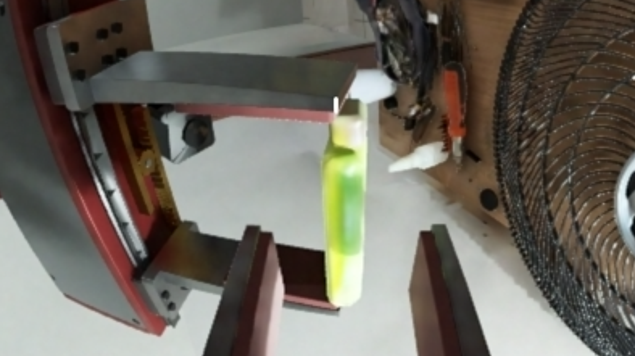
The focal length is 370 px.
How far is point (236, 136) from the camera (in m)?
1.025
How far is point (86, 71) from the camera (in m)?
0.083
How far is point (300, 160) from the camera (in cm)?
88.9
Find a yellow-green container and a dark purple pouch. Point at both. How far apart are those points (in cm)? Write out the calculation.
Yellow-green container: at (344, 200), depth ~ 9.1 cm
Dark purple pouch: at (423, 42), depth ~ 57.1 cm
Gap across the image ~ 26.2 cm
Depth gap = 57.1 - 9.1 = 48.0 cm
Distance = sqrt(gap across the image**2 + depth gap**2) = sqrt(26.2**2 + 48.0**2) = 54.7 cm
